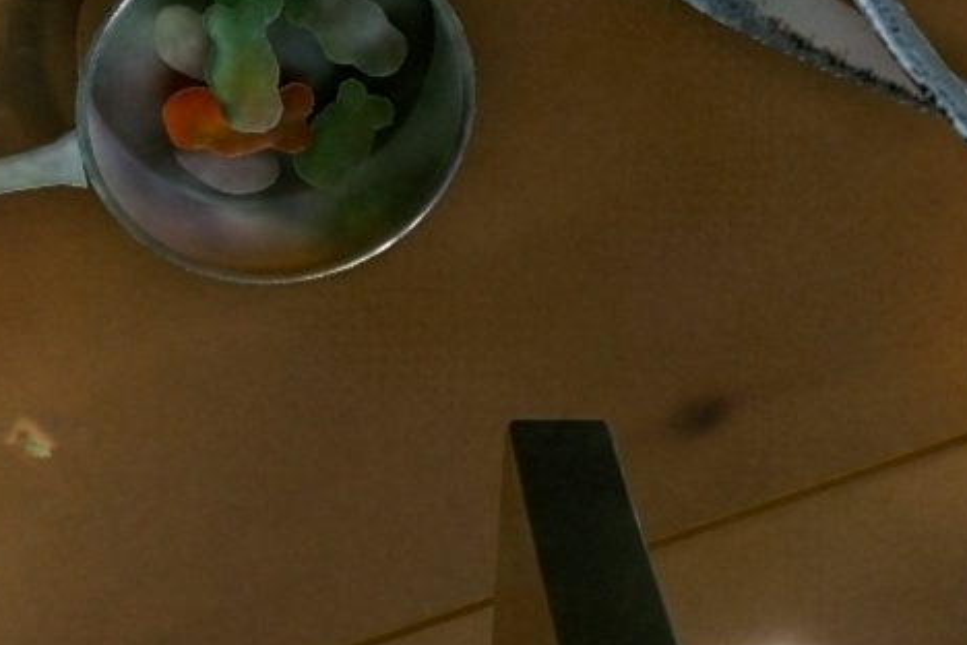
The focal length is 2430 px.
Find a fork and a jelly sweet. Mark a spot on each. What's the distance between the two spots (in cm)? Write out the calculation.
Fork: at (823, 34), depth: about 40.9 cm
Jelly sweet: at (230, 58), depth: about 39.1 cm
Offset across the image: about 10.0 cm
Depth offset = 40.9 - 39.1 = 1.8 cm
Total distance = sqrt(offset across the image^2 + depth offset^2) = sqrt(10.0^2 + 1.8^2) = 10.2 cm
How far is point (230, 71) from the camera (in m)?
0.39
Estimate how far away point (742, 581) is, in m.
0.47
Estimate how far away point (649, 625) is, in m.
0.15
